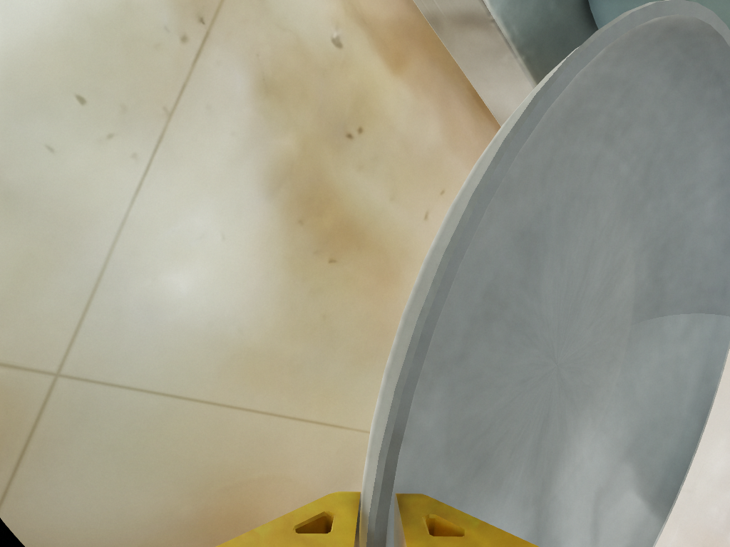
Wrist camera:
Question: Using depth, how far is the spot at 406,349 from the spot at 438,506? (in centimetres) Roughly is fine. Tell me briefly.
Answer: A string stretched from the spot at 406,349 to the spot at 438,506 would measure 3 cm.

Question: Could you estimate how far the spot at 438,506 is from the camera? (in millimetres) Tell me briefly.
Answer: Seen from the camera, the spot at 438,506 lies at a depth of 93 mm.

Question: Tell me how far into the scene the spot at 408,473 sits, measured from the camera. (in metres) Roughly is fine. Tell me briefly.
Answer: From where the picture was taken, the spot at 408,473 is about 0.12 m away.

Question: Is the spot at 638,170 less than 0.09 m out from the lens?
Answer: no

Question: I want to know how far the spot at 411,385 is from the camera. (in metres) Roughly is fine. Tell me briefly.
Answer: In camera coordinates, the spot at 411,385 has a depth of 0.08 m.

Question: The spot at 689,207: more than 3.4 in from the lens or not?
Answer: yes

